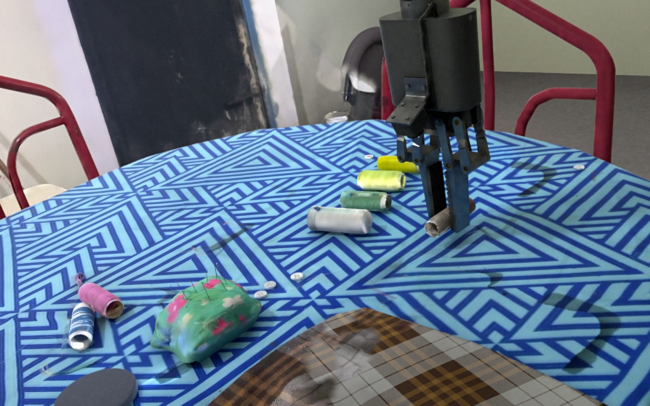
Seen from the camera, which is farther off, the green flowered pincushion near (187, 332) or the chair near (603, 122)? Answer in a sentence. Of the green flowered pincushion near (187, 332) and the chair near (603, 122), the one farther from the camera is the chair.
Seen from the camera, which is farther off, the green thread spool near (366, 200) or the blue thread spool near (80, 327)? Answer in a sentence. Of the green thread spool near (366, 200) and the blue thread spool near (80, 327), the one farther from the camera is the green thread spool.
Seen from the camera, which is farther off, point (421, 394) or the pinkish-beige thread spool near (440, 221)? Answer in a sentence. Of point (421, 394) and the pinkish-beige thread spool near (440, 221), the one farther from the camera is the pinkish-beige thread spool near (440, 221).
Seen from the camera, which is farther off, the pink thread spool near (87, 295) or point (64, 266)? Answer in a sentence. Of the pink thread spool near (87, 295) and point (64, 266), the one farther from the camera is point (64, 266).
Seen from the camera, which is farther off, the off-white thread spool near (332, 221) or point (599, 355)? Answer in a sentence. Of the off-white thread spool near (332, 221) and point (599, 355), the one farther from the camera is the off-white thread spool near (332, 221).
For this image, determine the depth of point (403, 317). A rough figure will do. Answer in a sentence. The estimated depth of point (403, 317) from the camera is 22 inches.
